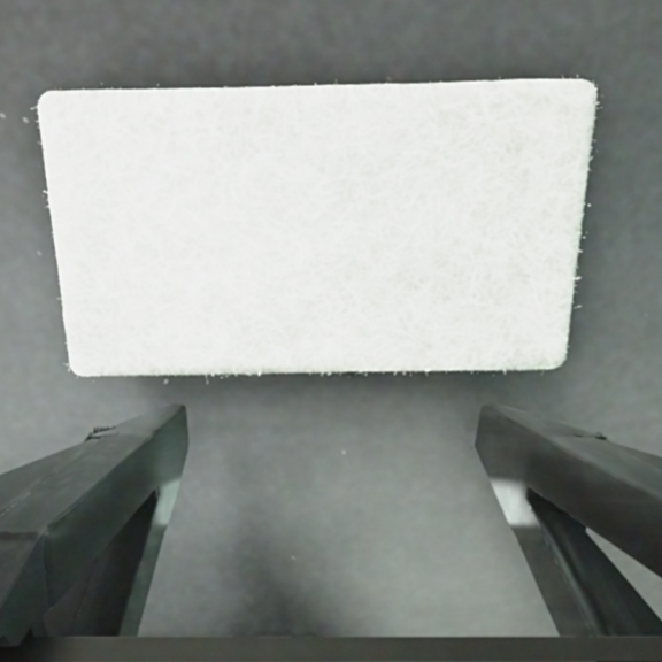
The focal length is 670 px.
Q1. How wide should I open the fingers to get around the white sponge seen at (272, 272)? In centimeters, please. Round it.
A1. I'd estimate 6 centimetres.

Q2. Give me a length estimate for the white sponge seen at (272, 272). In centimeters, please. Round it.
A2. Approximately 10 centimetres.

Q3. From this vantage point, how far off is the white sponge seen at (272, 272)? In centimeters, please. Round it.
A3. That's 13 centimetres.

